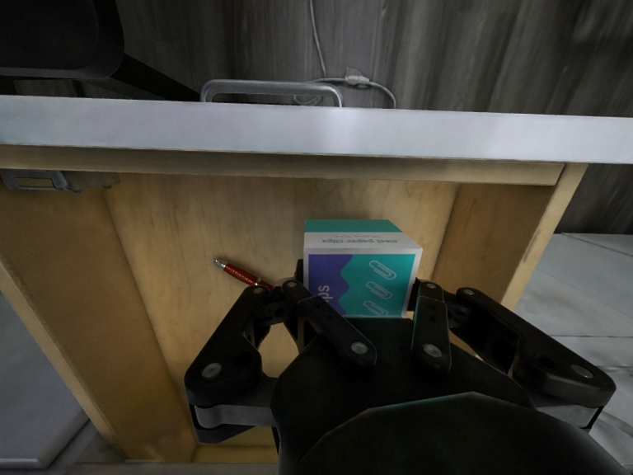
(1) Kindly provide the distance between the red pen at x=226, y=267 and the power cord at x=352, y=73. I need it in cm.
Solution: 83.1
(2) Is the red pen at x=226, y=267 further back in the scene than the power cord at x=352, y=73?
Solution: No
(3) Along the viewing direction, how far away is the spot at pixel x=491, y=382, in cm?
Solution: 6.5
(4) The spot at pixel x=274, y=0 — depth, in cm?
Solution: 66.5
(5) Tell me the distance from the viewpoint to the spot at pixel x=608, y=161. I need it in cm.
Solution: 9.4
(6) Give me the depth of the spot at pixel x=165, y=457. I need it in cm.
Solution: 29.6
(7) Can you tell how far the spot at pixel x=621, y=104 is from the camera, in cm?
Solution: 78.6
